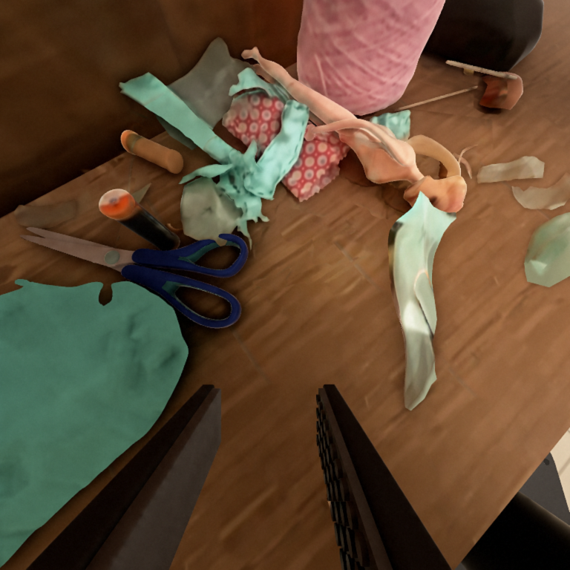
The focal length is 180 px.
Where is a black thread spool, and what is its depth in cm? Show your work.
Location: (155, 230)
Endpoints: (133, 232), (147, 210)
Size in the image = √((147 - 133)² + (232 - 210)²) = 26 px
Actual size ≈ 1.9 cm
Depth = focal length × actual size / size in the image = 180 × 1.9 / 26 = 13.2 cm
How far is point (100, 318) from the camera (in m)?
0.14
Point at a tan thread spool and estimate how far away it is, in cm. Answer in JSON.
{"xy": [152, 151], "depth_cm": 18.0}
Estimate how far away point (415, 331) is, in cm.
13.5
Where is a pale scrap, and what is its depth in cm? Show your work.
Location: (206, 208)
Endpoints: (181, 198), (236, 225)
Size in the image = √((236 - 181)² + (225 - 198)²) = 61 px
Actual size ≈ 6.0 cm
Depth = focal length × actual size / size in the image = 180 × 6.0 / 61 = 17.7 cm
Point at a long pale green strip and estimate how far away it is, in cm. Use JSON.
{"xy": [423, 225], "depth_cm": 13.2}
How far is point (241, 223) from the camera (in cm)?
17.4
